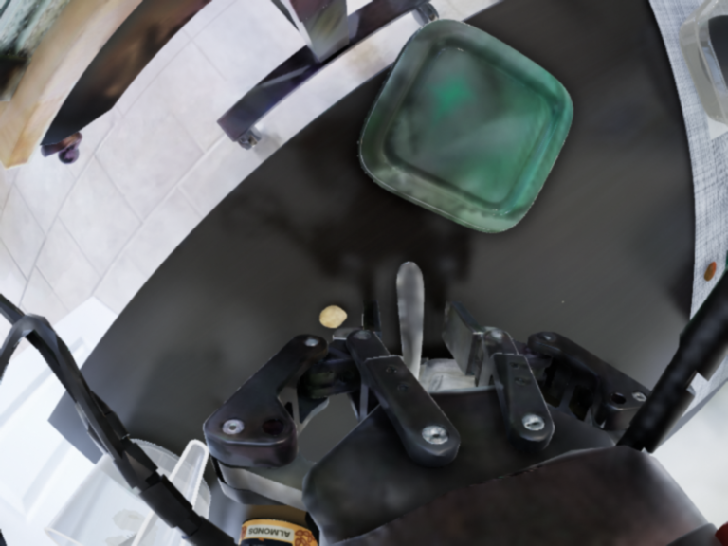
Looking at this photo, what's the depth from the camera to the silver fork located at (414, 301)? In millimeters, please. 171 millimeters
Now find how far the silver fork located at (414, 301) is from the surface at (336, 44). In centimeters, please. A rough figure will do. 65 centimeters
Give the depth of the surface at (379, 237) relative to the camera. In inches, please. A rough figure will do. 7 inches
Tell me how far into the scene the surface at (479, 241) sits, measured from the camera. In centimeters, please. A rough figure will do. 17 centimeters
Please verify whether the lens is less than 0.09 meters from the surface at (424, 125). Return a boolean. false
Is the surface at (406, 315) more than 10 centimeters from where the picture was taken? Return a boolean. true
